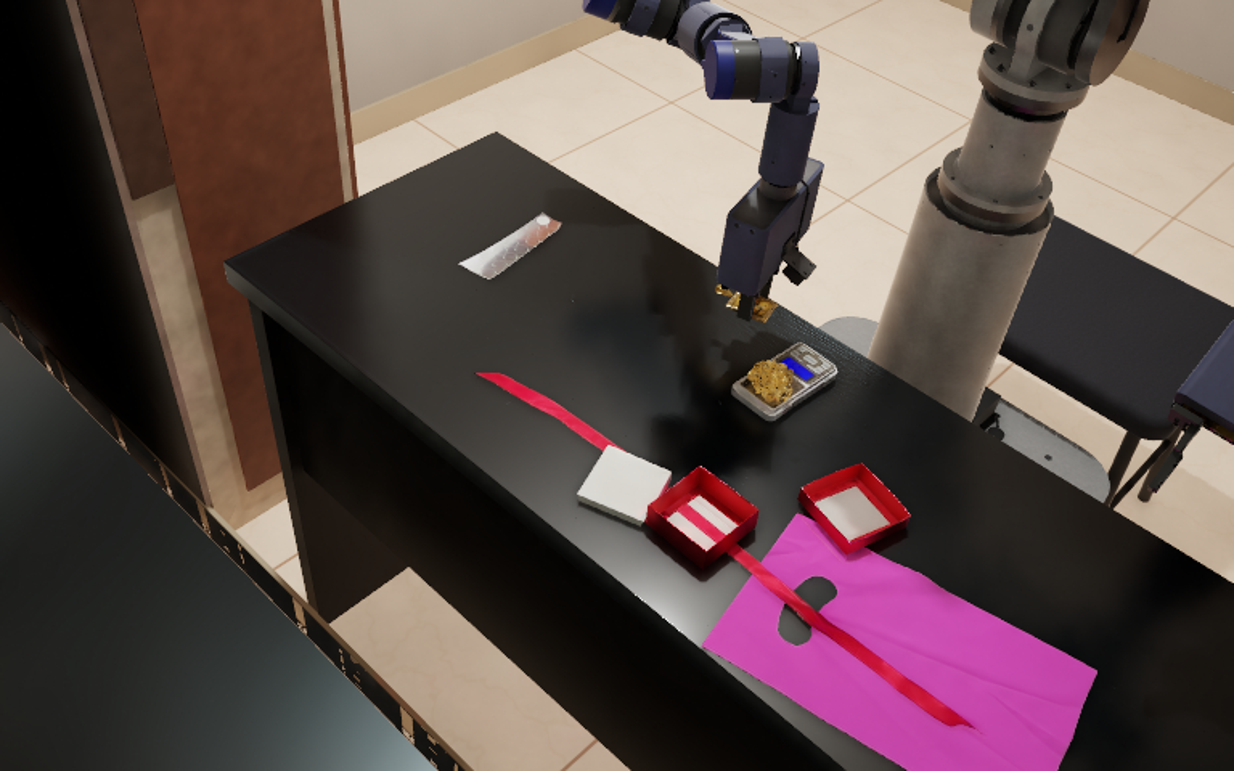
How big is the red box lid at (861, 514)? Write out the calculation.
Actual span ≈ 8.4 cm
Edges: (826, 475), (881, 537)
Span in pixels = √((881 - 826)² + (537 - 475)²) = 83 px
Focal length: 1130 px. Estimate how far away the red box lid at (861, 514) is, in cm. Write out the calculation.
Depth = focal length · actual span / span in pixels = 1130 · 8.4 / 83 = 114.4 cm
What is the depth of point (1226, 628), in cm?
106.9
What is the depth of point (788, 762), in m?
1.049
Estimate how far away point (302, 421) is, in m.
1.499
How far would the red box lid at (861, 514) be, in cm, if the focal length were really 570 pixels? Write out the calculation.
Depth = focal length · actual span / span in pixels = 570 · 8.4 / 83 = 57.7 cm
